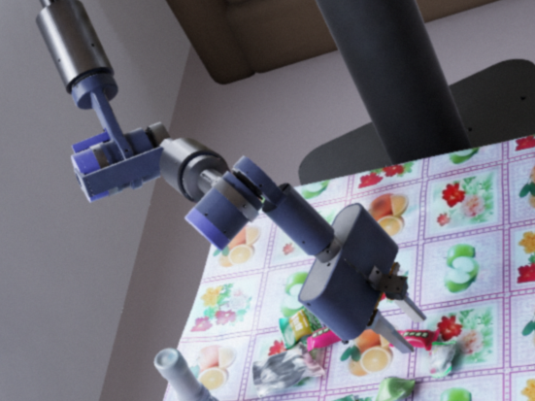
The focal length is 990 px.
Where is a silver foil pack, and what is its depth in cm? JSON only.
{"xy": [277, 377], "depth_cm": 135.7}
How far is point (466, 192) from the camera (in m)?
1.47
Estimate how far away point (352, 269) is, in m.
1.22
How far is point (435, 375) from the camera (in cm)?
127.3
